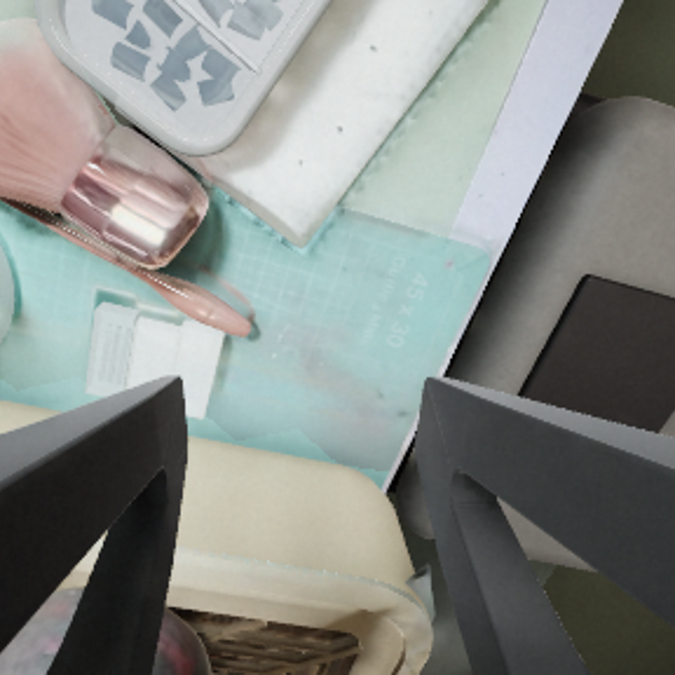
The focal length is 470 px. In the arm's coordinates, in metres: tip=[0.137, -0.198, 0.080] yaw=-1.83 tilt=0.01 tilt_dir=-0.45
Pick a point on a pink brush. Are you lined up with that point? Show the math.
Pink brush: pixel (24, 99)
Where the gripper would land: (282, 241)
Offset right in the image ≈ -0.071 m
Offset up in the image ≈ 0.047 m
Image right, in the arm's axes = (cos(yaw), sin(yaw)) = (cos(-1.83), sin(-1.83)) = (-0.256, -0.967)
Image up, in the arm's axes = (-sin(yaw), cos(yaw)) = (0.967, -0.256)
Move = offset right × image right + offset up × image up = -0.071 × (-0.256, -0.967) + 0.047 × (0.967, -0.256) = (0.064, 0.057) m
New position = tip + move = (0.137, -0.198) + (0.064, 0.057) = (0.201, -0.141) m
Length of the move = √(0.064² + 0.057²) = 0.086 m
Lined up (within 0.02 m)? 0.086 ≥ 0.02, so no
